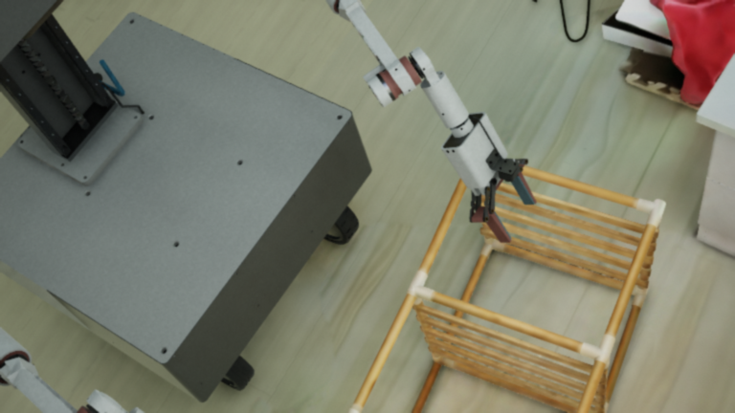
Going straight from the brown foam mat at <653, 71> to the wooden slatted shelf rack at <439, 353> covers 0.80 metres.
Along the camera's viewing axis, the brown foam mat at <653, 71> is 2.16 metres out.
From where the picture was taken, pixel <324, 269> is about 2.10 metres away.
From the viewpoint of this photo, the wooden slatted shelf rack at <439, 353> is 1.88 metres away.
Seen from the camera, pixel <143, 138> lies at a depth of 1.87 metres.
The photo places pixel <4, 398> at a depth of 2.10 metres.
